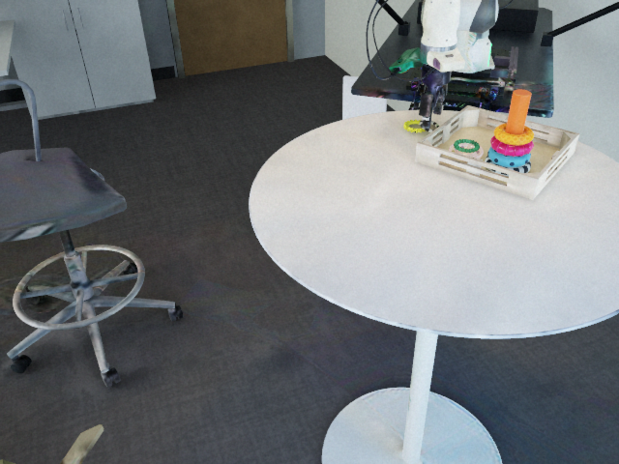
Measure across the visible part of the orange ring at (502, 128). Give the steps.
Real size ≈ 8.7 cm
Edge pixels: (494, 131), (533, 137)
Size in pixels = sqrt((533 - 494)^2 + (137 - 131)^2) = 39 px
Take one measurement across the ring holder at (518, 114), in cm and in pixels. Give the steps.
Real size ≈ 10.0 cm
Edge pixels: (513, 134), (522, 89)
Size in pixels = sqrt((522 - 513)^2 + (134 - 89)^2) = 46 px
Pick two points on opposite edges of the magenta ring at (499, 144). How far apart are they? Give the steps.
Real size ≈ 8.9 cm
Edge pixels: (491, 144), (530, 150)
Size in pixels = sqrt((530 - 491)^2 + (150 - 144)^2) = 39 px
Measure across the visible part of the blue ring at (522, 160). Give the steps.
Real size ≈ 9.2 cm
Edge pixels: (487, 155), (528, 161)
Size in pixels = sqrt((528 - 487)^2 + (161 - 155)^2) = 41 px
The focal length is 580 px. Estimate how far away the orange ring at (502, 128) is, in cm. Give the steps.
Depth = focal length * real size / size in pixels = 580 * 8.7 / 39 = 129.4 cm
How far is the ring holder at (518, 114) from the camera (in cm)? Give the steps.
Depth = focal length * real size / size in pixels = 580 * 10.0 / 46 = 126.1 cm
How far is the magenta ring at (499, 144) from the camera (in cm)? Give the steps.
Depth = focal length * real size / size in pixels = 580 * 8.9 / 39 = 132.4 cm
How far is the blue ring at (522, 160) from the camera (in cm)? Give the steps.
Depth = focal length * real size / size in pixels = 580 * 9.2 / 41 = 130.1 cm
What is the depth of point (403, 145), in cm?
151.5
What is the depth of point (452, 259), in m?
1.122
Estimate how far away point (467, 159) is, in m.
1.341
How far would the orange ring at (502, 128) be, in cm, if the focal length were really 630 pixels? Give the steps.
Depth = focal length * real size / size in pixels = 630 * 8.7 / 39 = 140.5 cm
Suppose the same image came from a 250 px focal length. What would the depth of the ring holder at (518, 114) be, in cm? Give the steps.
Depth = focal length * real size / size in pixels = 250 * 10.0 / 46 = 54.3 cm
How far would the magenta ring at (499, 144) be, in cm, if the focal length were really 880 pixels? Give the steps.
Depth = focal length * real size / size in pixels = 880 * 8.9 / 39 = 200.8 cm
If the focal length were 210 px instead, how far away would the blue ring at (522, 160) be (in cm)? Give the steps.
Depth = focal length * real size / size in pixels = 210 * 9.2 / 41 = 47.1 cm
